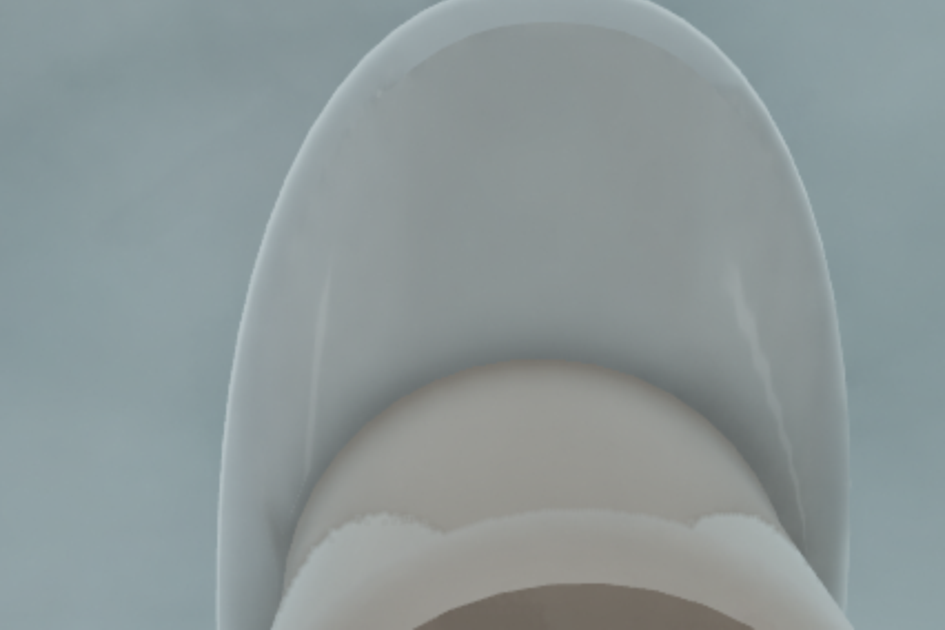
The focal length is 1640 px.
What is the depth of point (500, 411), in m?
0.084
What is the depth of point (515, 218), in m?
0.095
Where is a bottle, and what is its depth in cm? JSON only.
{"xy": [491, 171], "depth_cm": 9.5}
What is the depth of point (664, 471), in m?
0.073
